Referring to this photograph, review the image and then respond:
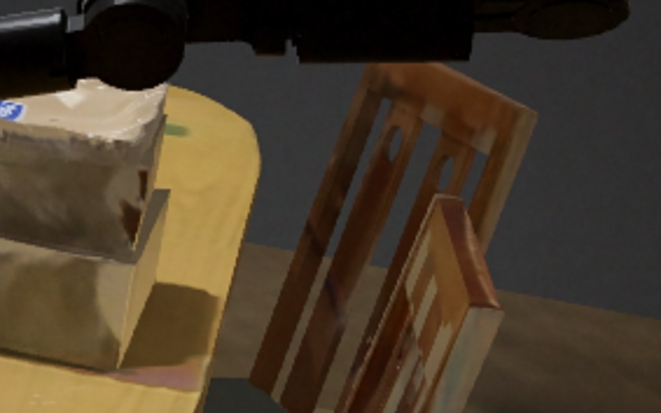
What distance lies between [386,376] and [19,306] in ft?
0.971

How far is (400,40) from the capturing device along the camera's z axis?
50.69 inches

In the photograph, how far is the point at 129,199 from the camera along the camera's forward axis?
145.4 cm

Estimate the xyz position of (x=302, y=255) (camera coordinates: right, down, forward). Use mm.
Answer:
(-30, 53, 2283)

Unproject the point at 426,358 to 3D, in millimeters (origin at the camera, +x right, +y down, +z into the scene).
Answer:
(65, 104, 1443)

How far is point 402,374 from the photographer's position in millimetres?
1546

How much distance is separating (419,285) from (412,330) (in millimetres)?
40

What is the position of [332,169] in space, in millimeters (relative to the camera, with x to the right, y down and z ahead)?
(2, -40, 2270)

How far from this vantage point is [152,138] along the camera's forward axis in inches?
61.82

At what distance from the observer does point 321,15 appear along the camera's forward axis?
1.277 metres

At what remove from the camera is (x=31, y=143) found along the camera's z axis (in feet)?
4.760

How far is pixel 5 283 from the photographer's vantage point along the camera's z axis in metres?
1.460

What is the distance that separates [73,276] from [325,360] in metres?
0.783

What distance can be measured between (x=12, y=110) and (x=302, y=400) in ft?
2.436

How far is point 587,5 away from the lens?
4.253ft

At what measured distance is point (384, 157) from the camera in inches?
86.99

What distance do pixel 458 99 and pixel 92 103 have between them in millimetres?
570
